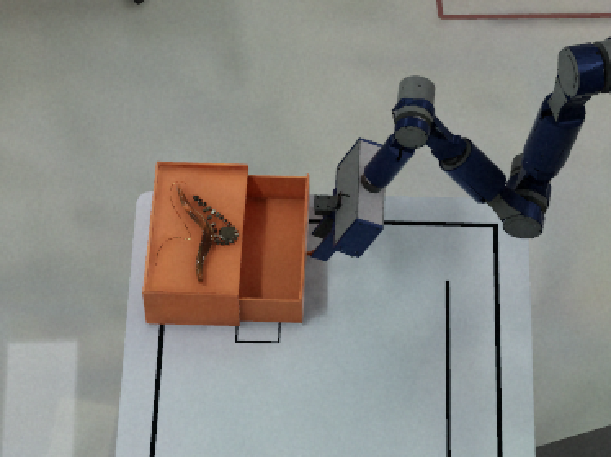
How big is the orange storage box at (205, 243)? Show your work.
True span: about 25.2 cm
Endpoints: (147, 242), (306, 247)
Span in pixels = sqrt((306 - 147)^2 + (247 - 242)^2) = 159 px
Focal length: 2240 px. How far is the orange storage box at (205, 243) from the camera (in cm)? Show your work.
Depth = focal length * true span / span in pixels = 2240 * 25.2 / 159 = 355.0 cm
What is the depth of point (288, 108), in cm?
463.1
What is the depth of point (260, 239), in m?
3.478
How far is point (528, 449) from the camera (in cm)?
328.4
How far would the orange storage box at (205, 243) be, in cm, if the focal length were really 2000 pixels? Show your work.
Depth = focal length * true span / span in pixels = 2000 * 25.2 / 159 = 317.0 cm
